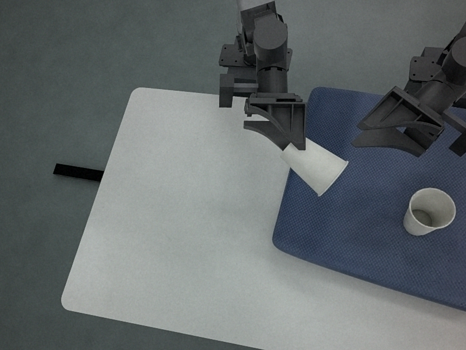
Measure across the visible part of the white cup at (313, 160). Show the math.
Physical span: about 6.3 cm
Endpoints: (299, 175), (325, 149)
Apparent span = sqrt((325 - 299)^2 + (175 - 149)^2) = 37 px
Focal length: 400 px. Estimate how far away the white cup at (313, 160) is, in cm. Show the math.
Distance from the camera = focal length * physical span / apparent span = 400 * 6.3 / 37 = 68.1 cm
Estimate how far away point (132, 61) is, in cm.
209.5
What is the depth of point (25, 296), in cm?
178.9
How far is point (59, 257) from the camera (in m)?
1.816
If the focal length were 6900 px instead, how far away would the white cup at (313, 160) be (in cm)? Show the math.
Distance from the camera = focal length * physical span / apparent span = 6900 * 6.3 / 37 = 1174.9 cm
